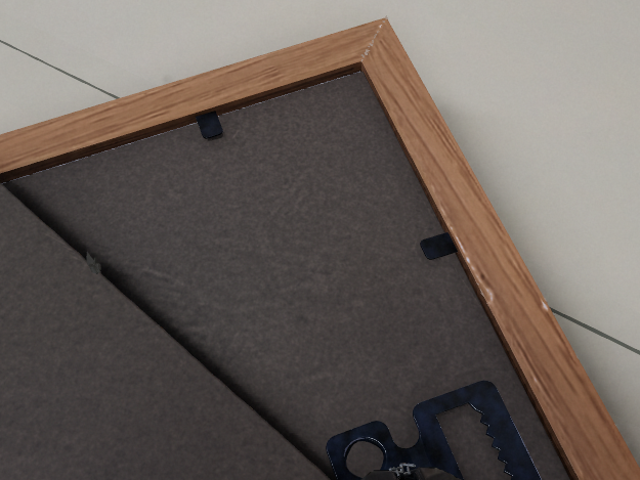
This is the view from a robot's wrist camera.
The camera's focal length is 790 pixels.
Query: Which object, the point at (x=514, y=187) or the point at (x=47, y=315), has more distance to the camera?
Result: point at (x=514, y=187)
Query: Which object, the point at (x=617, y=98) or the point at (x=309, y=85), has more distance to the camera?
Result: point at (x=617, y=98)
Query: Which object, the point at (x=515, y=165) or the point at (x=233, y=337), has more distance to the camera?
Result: point at (x=515, y=165)
